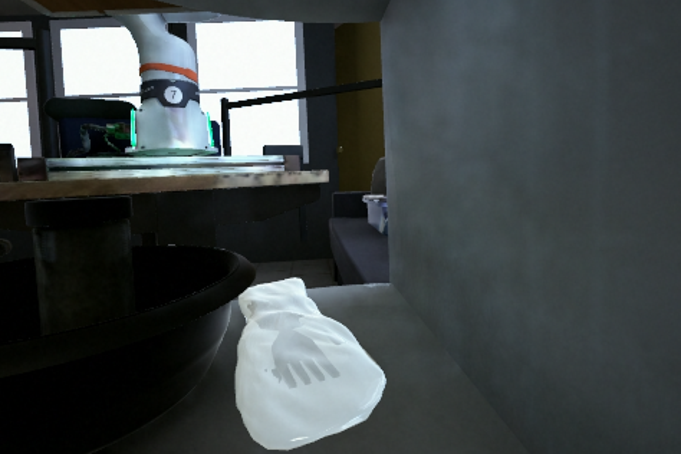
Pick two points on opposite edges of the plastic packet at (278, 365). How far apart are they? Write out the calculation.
Physical size ≈ 6.6 cm
Edge pixels: (235, 381), (354, 338)
Apparent size = √((354 - 235)² + (381 - 338)²) = 127 px
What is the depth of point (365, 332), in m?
0.224
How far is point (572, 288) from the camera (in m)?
0.098
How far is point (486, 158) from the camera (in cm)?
14.2
